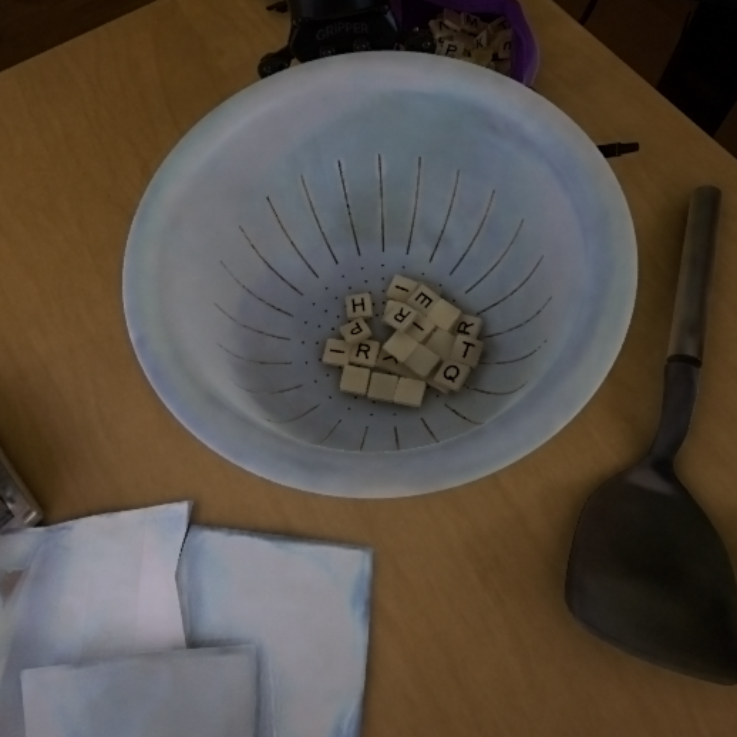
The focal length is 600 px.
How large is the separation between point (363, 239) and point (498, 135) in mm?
140

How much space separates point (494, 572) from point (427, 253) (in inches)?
8.86

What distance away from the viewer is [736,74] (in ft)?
2.457

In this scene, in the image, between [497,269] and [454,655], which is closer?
[454,655]

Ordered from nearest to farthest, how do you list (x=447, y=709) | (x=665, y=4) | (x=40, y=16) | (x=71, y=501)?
(x=447, y=709) < (x=71, y=501) < (x=665, y=4) < (x=40, y=16)

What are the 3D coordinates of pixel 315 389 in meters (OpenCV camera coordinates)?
(-0.038, 0.013, 0.434)

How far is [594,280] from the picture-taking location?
0.984 feet

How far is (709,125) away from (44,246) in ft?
2.838

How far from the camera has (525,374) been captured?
36.9cm

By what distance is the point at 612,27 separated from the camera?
1.514 m

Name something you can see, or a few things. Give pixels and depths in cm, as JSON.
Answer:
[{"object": "spatula", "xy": [648, 586], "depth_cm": 36.0}, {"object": "white colander bowl", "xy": [208, 350], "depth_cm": 34.7}]

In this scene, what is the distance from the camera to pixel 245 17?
0.594 meters

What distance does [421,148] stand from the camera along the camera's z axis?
0.396 metres

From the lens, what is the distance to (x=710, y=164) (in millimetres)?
491

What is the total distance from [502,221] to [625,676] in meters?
0.285

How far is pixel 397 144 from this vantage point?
15.62 inches

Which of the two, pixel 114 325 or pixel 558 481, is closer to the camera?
pixel 558 481

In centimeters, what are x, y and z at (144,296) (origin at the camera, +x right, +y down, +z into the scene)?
(-11.6, -3.8, 30.7)
